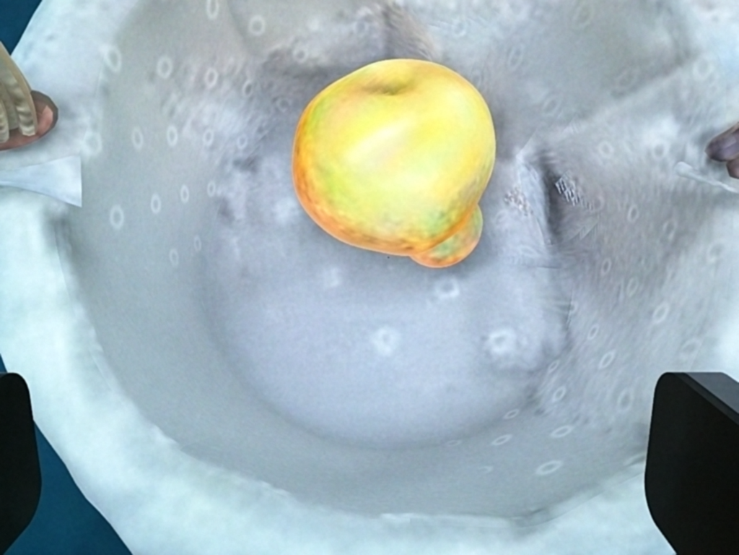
Roughly how far is the point at (123, 240) from the yellow pear at (417, 200) in the actual scene (cm)? ~9.3 cm
Roughly how far is the point at (236, 371) from the point at (230, 100) in the actual scene (cm)? ~10.4 cm
Roughly how far is the point at (539, 80) from the point at (680, 52) in the actual scene (cm)? ~4.9 cm
